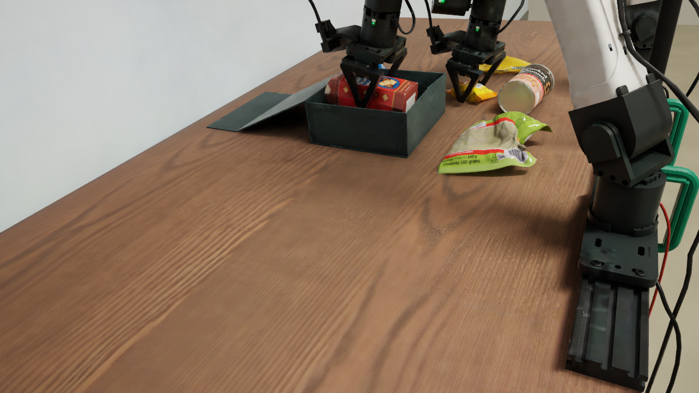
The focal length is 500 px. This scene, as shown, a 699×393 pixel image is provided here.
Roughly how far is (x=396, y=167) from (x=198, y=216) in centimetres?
30.3

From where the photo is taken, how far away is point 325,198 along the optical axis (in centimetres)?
71.0

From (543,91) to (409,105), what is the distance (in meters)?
0.256

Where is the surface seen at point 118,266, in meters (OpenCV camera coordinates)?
(-0.286, 0.086, 0.616)

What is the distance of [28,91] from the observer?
2.394 ft

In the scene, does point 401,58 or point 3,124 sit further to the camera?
point 401,58

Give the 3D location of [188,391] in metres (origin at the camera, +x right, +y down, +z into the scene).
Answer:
(-0.145, 0.176, 0.448)

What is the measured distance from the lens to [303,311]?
0.522 meters

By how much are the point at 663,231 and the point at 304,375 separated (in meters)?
1.736

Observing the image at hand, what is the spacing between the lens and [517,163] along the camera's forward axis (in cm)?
71.0

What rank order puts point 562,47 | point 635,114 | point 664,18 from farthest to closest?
point 664,18, point 562,47, point 635,114

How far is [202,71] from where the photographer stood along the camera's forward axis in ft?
3.388

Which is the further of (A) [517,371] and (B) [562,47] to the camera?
(B) [562,47]

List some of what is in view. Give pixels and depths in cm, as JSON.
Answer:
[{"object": "dark green box", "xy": [394, 142], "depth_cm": 79.4}, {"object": "green snack bag", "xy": [502, 143], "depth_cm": 74.2}]

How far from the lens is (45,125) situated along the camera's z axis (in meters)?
0.760

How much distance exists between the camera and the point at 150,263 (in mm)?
614

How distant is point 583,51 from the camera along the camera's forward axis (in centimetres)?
49.5

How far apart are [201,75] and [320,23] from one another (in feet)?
1.164
